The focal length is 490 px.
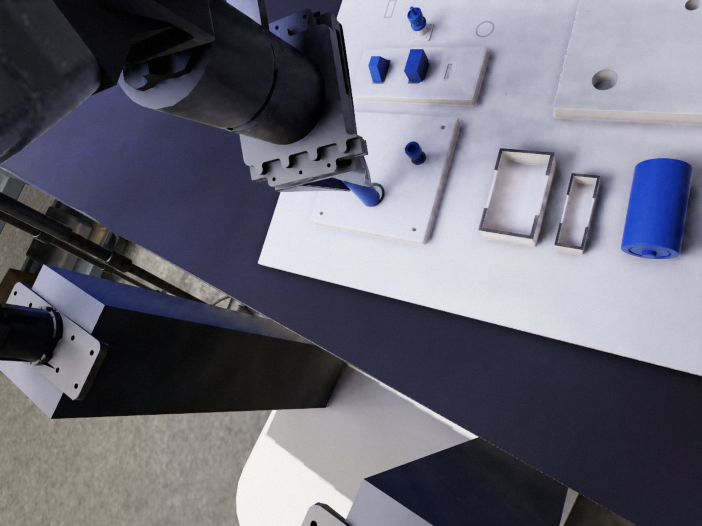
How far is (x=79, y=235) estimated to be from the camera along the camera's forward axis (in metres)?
1.01

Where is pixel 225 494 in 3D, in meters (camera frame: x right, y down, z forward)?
(-0.394, 0.725, 1.522)

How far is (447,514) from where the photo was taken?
0.38m

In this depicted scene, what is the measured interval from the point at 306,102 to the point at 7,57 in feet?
0.57

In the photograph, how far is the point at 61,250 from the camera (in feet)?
5.97

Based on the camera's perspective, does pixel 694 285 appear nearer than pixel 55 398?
Yes

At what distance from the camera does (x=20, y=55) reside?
11.8 cm

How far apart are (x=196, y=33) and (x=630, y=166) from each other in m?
0.30

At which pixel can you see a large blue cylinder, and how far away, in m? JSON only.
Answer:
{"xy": [649, 208], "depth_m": 0.303}

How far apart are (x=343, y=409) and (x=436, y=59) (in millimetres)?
854

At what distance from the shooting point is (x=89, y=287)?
607 millimetres

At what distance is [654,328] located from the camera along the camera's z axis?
0.31 meters

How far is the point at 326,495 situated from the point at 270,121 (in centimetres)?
100.2

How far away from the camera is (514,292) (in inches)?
14.04

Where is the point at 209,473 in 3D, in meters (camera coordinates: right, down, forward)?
(-0.454, 0.677, 1.565)

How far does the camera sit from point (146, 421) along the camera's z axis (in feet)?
5.68

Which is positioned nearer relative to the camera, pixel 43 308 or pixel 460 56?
pixel 460 56

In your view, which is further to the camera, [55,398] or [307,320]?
[55,398]
